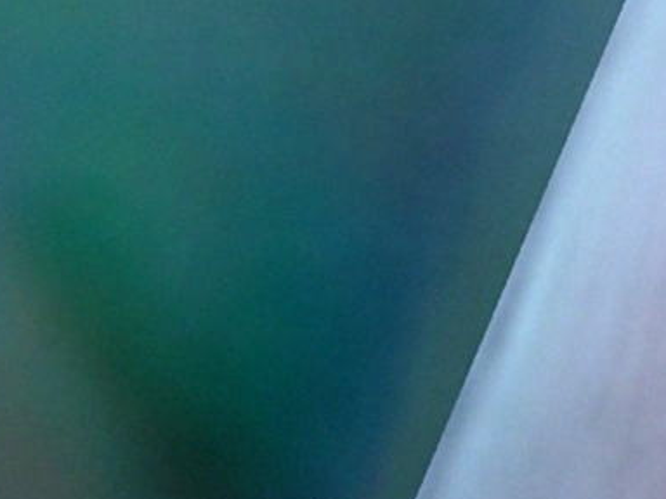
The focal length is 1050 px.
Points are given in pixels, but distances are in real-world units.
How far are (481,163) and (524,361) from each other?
0.04 m

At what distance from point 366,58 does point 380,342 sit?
51mm

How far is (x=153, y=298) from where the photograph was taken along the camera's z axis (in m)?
0.18

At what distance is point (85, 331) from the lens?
0.598 ft

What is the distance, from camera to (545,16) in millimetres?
181

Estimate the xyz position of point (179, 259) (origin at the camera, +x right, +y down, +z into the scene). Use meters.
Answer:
(-0.026, 0.002, 0.182)

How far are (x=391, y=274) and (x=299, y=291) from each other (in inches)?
0.62

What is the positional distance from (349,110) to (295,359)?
0.04m

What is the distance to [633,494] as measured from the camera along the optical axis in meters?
0.16

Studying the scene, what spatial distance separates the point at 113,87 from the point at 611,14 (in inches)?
3.49

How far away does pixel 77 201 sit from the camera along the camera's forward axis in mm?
189

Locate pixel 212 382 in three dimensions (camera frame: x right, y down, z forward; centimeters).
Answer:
(-2.0, 2.2, 17.6)

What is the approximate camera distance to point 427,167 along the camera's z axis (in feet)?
0.59

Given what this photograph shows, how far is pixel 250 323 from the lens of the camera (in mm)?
177

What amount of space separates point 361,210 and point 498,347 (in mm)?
33

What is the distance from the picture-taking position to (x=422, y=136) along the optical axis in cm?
18.0

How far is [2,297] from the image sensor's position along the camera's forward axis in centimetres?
18.7

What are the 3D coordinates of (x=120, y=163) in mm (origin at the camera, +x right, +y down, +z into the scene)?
(-37, -15, 189)
